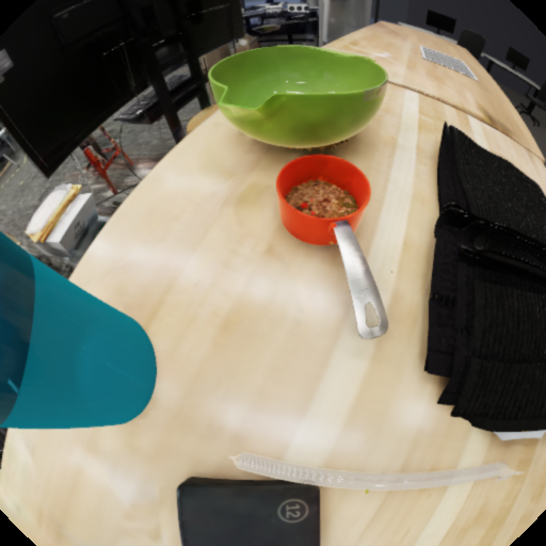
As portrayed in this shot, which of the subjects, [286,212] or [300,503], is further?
[286,212]

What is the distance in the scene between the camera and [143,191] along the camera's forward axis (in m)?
0.24

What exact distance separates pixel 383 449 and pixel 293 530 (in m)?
0.08

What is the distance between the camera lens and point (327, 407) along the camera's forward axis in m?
0.14

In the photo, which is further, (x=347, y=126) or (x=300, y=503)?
(x=347, y=126)

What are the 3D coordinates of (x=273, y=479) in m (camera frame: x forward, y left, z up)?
(0.124, 0.000, -0.135)

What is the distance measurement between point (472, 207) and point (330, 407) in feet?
0.75

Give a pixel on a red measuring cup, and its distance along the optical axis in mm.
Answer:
[353, 265], 149 mm

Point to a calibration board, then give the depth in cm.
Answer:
(445,60), 49.0 cm

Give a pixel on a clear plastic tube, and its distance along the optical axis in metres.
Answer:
(277,472), 0.115 metres

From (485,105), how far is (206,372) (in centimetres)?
74.7

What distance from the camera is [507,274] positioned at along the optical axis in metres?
0.14

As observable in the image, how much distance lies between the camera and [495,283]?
0.14 m

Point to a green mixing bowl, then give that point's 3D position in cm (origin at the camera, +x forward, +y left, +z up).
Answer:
(275, 107), at (16.2, -0.2, 12.7)

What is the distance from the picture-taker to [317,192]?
0.21 m

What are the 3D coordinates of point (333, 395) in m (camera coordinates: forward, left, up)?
(0.147, -0.040, -0.080)

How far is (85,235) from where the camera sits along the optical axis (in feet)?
3.81

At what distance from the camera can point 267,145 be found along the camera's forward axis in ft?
0.85

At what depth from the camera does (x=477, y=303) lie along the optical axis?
0.14 metres

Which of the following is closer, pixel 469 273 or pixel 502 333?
pixel 502 333

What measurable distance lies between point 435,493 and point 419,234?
0.22 metres
